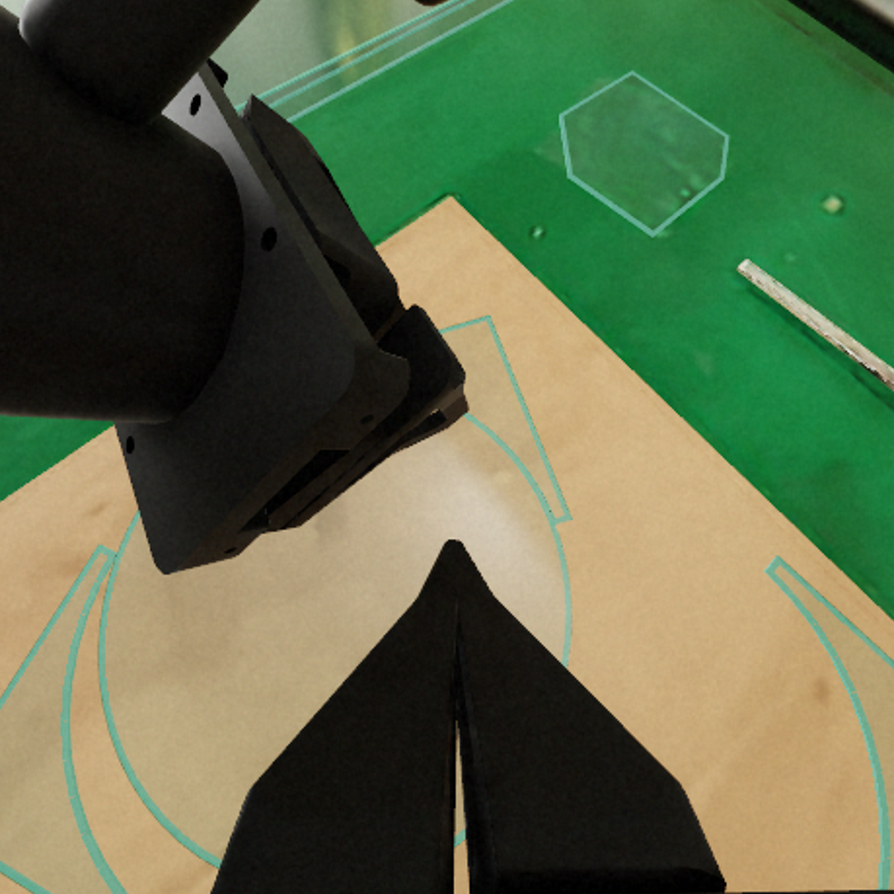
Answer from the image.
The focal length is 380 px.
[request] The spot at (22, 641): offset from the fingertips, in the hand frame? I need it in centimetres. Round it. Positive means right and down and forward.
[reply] -17, +6, +1
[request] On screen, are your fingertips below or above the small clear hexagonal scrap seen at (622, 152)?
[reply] below
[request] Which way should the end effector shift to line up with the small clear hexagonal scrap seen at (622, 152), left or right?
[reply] right
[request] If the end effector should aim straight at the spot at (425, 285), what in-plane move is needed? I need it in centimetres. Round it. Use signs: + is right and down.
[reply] -1, -7
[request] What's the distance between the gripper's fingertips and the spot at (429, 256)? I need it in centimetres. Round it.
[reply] 15
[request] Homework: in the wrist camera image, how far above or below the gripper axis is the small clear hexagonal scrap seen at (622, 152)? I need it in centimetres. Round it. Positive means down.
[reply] -13
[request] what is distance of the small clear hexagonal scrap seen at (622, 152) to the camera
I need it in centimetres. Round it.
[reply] 21
